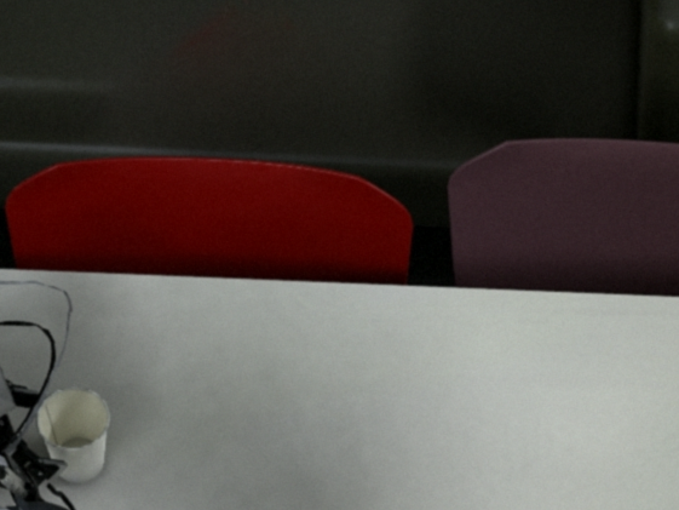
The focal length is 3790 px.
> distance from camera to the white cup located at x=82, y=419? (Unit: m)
around 4.04 m
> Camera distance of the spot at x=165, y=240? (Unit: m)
around 4.33 m
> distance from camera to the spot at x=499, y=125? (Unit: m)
around 4.78 m
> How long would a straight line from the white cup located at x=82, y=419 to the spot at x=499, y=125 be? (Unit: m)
around 0.94 m
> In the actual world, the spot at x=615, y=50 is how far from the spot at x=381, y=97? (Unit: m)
around 0.31 m
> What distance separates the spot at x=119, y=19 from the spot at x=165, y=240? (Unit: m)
around 0.63 m
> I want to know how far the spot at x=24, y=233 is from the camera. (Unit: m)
around 4.30 m
